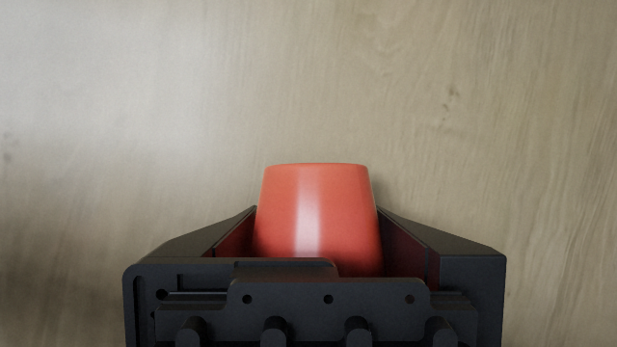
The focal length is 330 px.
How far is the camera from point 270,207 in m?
0.14

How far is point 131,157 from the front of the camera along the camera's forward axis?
18.4 centimetres

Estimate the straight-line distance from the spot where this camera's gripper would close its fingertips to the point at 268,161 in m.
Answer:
0.05

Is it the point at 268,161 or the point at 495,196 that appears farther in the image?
the point at 495,196

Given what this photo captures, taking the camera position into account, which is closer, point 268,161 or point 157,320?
point 157,320

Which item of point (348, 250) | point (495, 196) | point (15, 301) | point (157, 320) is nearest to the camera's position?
point (157, 320)

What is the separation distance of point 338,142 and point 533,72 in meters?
0.14

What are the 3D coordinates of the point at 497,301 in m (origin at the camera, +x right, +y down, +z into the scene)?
(0.058, 0.039, 0.100)

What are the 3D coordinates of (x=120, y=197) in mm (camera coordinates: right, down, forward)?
(-106, 13, 185)

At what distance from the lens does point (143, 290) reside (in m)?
0.09

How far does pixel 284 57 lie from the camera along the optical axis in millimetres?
193

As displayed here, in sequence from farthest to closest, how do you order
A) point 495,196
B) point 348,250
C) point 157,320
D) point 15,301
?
point 495,196 → point 15,301 → point 348,250 → point 157,320

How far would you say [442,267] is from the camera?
0.323 feet

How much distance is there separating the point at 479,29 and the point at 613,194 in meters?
0.16

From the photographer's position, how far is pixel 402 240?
5.04 inches

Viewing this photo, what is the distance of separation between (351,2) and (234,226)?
15.1cm

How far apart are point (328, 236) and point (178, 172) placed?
10.4 centimetres

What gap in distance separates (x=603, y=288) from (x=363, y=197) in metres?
0.23

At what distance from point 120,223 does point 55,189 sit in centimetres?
3.8

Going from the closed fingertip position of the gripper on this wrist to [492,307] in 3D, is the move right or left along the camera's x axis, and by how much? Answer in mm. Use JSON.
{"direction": "right", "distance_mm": 51}

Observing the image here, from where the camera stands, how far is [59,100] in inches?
6.95

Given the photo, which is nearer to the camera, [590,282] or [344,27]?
[344,27]

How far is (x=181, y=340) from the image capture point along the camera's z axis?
76mm

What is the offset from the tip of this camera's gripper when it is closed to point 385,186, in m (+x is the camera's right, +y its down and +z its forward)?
(0.044, -0.015, 0.032)

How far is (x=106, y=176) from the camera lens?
183mm

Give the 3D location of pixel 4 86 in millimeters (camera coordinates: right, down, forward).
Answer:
(-160, -46, 172)

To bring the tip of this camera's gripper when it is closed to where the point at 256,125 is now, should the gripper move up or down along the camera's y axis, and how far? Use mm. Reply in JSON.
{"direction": "up", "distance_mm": 51}
